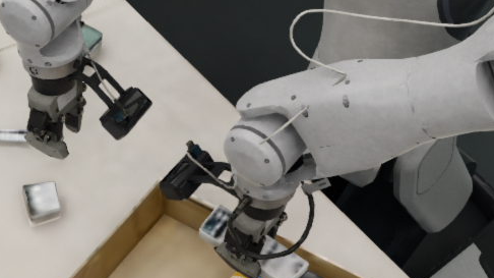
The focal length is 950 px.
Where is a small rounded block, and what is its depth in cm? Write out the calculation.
Position in the image: (44, 209)
Edges: (37, 183), (46, 222)
Apparent size = sqrt((46 - 37)^2 + (222 - 183)^2) = 40 px
True size ≈ 5.7 cm
Depth = focal length * true size / apparent size = 950 * 5.7 / 40 = 135.4 cm
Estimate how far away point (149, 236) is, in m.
1.33
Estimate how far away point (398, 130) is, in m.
0.90
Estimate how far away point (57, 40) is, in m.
1.19
